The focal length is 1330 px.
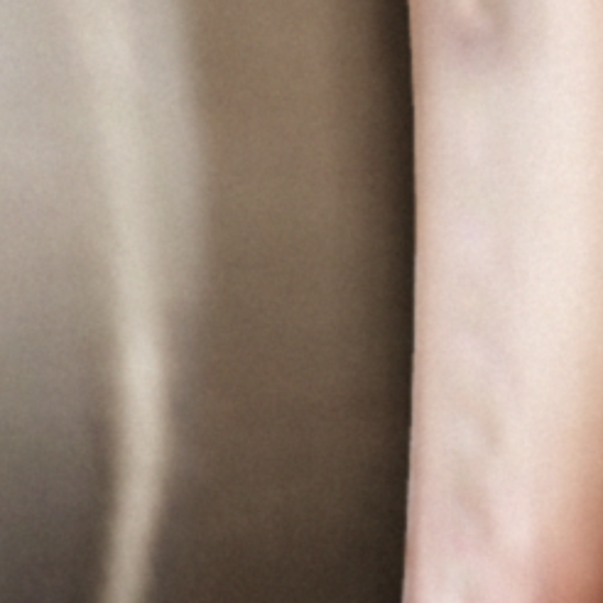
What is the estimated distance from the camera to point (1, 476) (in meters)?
0.10

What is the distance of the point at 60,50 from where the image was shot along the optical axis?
0.291ft

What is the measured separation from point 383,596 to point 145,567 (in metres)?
0.02

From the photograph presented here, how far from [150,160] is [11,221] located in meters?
0.01

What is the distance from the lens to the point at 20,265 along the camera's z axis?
93 mm

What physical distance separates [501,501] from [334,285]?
0.069ft

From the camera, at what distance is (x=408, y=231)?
90mm

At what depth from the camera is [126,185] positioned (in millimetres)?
90

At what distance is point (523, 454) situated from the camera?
3.02 inches

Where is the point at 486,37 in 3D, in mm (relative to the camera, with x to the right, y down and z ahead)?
(10, -14, 70)

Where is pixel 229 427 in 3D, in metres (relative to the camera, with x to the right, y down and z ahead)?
(-0.005, 0.009, 0.097)

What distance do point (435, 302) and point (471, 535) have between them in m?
0.01

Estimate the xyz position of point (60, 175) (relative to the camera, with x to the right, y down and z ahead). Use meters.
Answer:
(-0.016, -0.009, 0.090)

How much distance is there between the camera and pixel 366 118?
8.8 cm

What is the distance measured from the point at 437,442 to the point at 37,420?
0.105 ft

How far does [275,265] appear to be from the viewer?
92 millimetres

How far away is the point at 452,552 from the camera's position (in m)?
0.08
